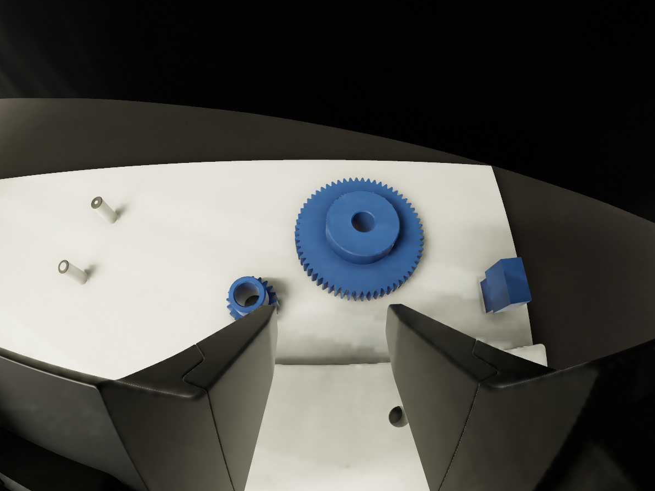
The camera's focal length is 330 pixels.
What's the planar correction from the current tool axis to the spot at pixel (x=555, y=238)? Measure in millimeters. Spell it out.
one hundred forty-six millimetres right; three millimetres up
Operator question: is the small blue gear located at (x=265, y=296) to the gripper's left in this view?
yes
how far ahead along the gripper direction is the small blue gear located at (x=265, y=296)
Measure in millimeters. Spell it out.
thirty-five millimetres
